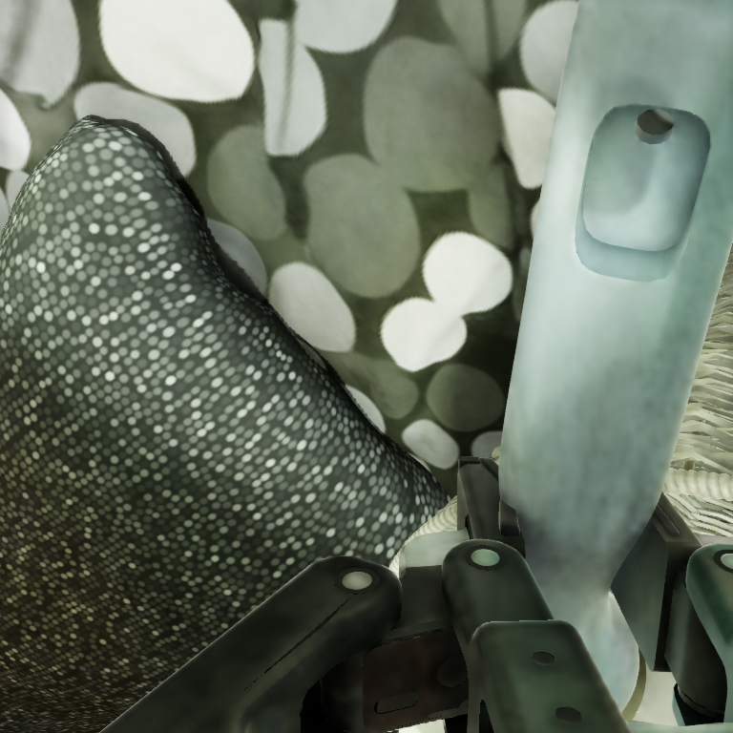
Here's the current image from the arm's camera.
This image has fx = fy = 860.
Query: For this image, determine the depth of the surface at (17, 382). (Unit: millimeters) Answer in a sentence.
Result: The z-distance from the camera to the surface at (17, 382) is 545 mm.
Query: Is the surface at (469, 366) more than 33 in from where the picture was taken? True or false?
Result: False.
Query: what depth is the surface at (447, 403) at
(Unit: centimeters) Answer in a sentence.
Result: The range from the camera to the surface at (447, 403) is 58.2 cm.
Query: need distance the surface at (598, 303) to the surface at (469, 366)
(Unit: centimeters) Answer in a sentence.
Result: A string stretched from the surface at (598, 303) to the surface at (469, 366) would measure 45.6 cm.
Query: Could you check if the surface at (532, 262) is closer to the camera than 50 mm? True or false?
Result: False.
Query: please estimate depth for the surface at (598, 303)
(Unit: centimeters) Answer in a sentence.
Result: The camera sees the surface at (598, 303) at a depth of 10.7 cm.
